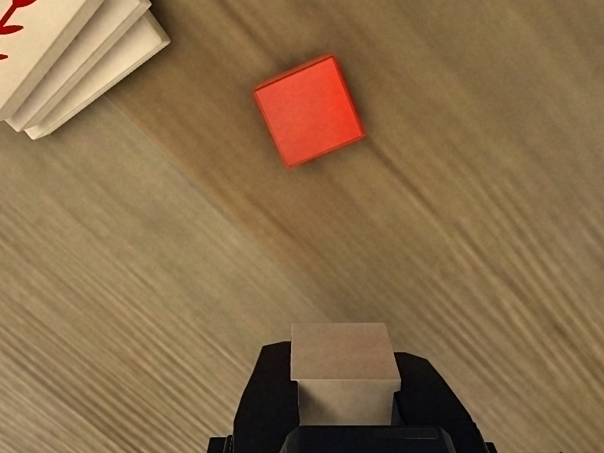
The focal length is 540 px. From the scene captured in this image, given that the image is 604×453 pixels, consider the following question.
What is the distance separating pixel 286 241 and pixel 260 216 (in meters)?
0.015

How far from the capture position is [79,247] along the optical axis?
22.7 cm

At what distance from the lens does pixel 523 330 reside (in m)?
0.240

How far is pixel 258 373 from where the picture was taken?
0.143 metres

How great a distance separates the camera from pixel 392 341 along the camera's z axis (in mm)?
242

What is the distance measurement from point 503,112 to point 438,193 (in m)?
0.039

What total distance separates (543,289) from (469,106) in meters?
0.086

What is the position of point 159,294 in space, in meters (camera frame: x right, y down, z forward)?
(-0.062, 0.029, 0.235)

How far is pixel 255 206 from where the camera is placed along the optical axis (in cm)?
22.1

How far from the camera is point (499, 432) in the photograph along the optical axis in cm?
25.9

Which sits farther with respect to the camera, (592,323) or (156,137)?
(592,323)

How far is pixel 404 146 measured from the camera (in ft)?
0.696

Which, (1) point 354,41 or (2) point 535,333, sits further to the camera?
(2) point 535,333

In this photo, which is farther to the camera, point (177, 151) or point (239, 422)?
point (177, 151)

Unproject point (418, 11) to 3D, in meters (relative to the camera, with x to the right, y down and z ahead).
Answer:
(0.042, -0.077, 0.195)

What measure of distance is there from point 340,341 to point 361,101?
9.6 cm

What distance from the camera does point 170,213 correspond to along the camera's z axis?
0.729ft
